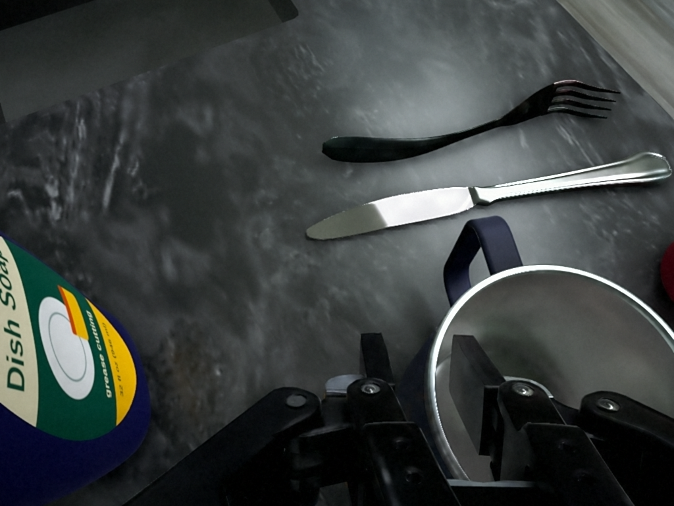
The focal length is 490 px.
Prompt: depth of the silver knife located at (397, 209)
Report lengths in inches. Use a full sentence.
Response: Measured from the camera, the silver knife located at (397, 209) is 11.5 inches away.

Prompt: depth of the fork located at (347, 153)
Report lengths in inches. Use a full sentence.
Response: Measured from the camera, the fork located at (347, 153) is 11.7 inches away.

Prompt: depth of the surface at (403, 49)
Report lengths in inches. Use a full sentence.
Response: Measured from the camera, the surface at (403, 49) is 13.7 inches away.

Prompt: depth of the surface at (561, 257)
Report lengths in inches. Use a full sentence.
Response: Measured from the camera, the surface at (561, 257) is 11.1 inches away.

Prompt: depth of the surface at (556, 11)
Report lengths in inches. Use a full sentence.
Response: Measured from the camera, the surface at (556, 11) is 14.3 inches away.

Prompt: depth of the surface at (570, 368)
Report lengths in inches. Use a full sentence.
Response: Measured from the camera, the surface at (570, 368) is 8.7 inches away.

